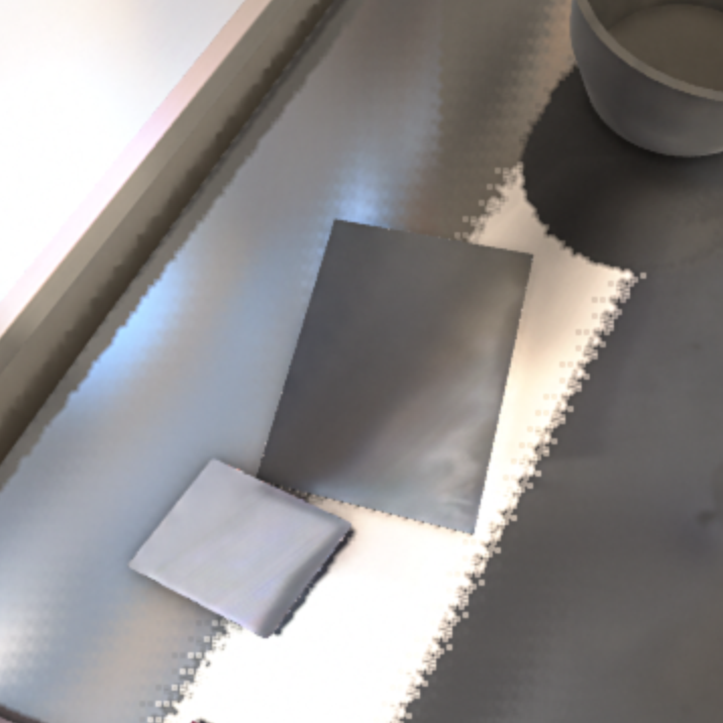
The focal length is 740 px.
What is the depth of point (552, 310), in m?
0.56
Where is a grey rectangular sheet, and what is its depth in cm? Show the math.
Location: (400, 378)
Endpoints: (364, 506), (432, 236)
Size in pixels = sqrt((432 - 364)^2 + (506 - 236)^2) = 278 px
True size ≈ 21.8 cm
Distance from the camera = focal length * true size / size in pixels = 740 * 21.8 / 278 = 58.0 cm
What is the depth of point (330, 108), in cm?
64.2
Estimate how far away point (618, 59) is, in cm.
49.3
